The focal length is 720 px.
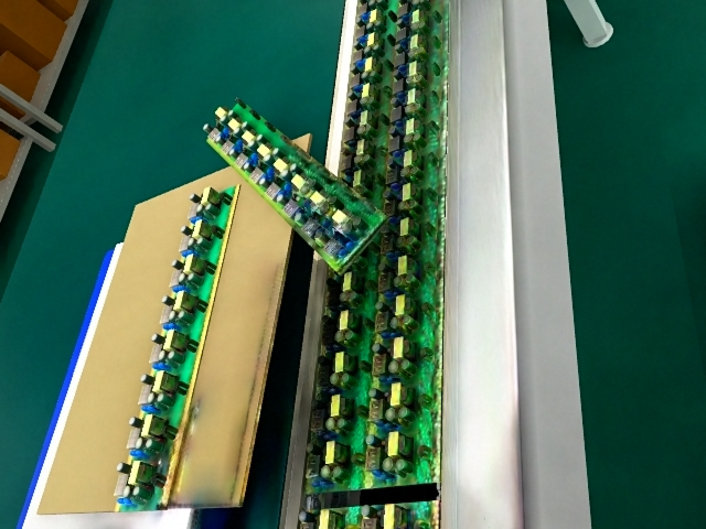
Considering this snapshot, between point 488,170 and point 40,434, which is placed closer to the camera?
point 488,170

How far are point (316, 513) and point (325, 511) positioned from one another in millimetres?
21

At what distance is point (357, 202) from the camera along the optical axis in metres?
0.462

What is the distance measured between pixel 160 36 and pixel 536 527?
786 millimetres

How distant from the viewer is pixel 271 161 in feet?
1.728

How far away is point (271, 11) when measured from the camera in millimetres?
773

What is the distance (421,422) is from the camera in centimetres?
42.9

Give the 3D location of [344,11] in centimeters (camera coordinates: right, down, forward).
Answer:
(-0.8, -24.4, 68.9)

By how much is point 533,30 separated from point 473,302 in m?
0.296

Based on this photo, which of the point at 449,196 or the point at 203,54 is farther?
the point at 203,54

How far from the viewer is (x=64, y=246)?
81.2 cm

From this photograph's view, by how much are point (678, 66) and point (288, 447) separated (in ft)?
3.660

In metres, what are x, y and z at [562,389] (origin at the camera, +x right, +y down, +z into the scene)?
(0.133, 0.080, 0.455)

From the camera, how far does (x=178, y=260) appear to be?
53.9 cm

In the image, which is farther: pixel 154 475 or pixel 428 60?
pixel 428 60

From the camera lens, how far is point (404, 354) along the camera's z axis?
448mm

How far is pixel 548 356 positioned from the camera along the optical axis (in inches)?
17.73
